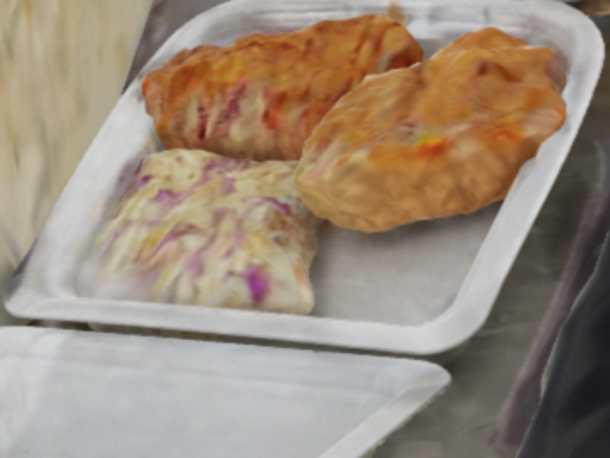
[request] Judge whether the spot at column 563, row 130 lies more than 50 centimeters away from the camera. True or false?
[reply] true
[request] I want to know how far the spot at column 599, row 200 is from the camera.
[reply] about 64.9 centimeters
[request] From the spot at column 563, row 130, how far is the spot at column 377, row 249?
[reply] about 8.7 centimeters
[request] Is the spot at column 88, row 450 less than 33 centimeters out from the lens? True or false?
[reply] false
[request] For this image, determine the depth of the spot at column 205, row 173.
[reply] about 68.2 centimeters
